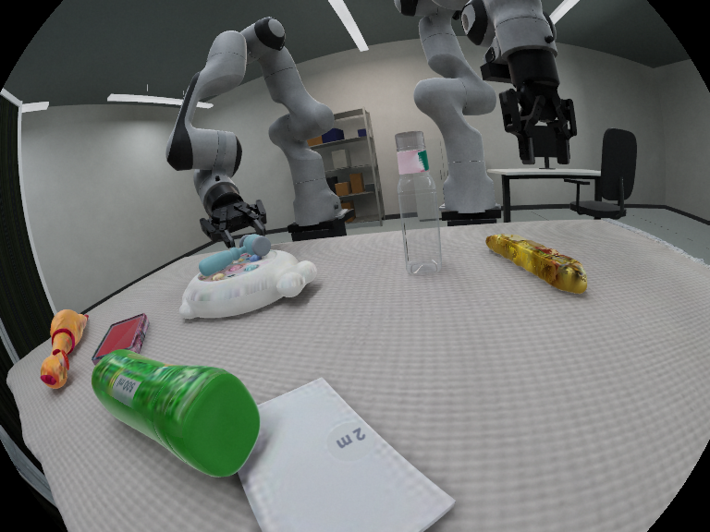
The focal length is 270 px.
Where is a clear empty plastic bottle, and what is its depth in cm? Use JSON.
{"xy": [412, 205], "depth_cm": 36.4}
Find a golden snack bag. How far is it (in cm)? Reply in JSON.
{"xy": [550, 260], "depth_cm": 28.8}
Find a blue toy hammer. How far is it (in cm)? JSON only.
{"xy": [215, 260], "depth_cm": 39.4}
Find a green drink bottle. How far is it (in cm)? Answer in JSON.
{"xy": [152, 395], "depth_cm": 11.9}
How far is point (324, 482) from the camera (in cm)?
12.0
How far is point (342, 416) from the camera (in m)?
0.168
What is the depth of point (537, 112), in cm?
26.5
